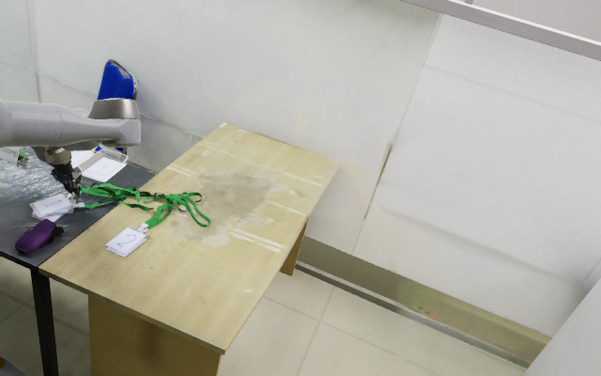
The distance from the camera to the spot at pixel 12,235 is 1.35 m.
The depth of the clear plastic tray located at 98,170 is 1.71 m.
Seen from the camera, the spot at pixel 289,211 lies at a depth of 1.77 m.
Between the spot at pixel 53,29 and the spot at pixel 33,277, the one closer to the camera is the spot at pixel 33,277.
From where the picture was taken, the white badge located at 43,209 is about 1.45 m away.
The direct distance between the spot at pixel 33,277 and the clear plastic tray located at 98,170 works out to 0.48 m.
